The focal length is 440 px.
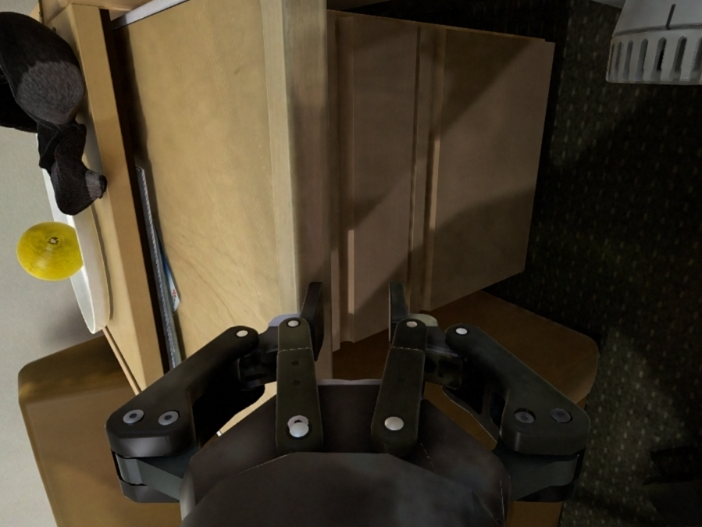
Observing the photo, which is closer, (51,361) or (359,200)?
(359,200)

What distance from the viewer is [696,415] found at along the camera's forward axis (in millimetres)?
701

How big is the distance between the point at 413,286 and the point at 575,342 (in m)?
0.325

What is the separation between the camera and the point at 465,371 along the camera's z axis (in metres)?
0.163

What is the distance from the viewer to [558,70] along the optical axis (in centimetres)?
74.3

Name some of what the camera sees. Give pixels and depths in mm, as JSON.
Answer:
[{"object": "yellow lemon", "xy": [61, 244], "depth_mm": 474}]

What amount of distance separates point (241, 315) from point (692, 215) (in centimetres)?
68.3

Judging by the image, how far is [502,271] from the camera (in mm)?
760

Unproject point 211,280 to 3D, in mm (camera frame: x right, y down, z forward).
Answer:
(-101, 12, 327)

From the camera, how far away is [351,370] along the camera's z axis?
26.44 inches

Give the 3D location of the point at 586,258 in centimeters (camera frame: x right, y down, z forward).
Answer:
(42.6, -0.9, 78.4)

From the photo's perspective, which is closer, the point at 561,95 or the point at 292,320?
the point at 292,320

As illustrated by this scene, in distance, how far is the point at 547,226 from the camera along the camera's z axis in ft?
2.724

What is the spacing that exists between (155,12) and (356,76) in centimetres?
22.1

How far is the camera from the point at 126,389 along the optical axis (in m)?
0.845

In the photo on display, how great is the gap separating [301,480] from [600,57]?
0.820 meters

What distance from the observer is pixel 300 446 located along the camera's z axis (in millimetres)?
111

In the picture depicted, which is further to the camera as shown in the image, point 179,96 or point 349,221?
point 349,221
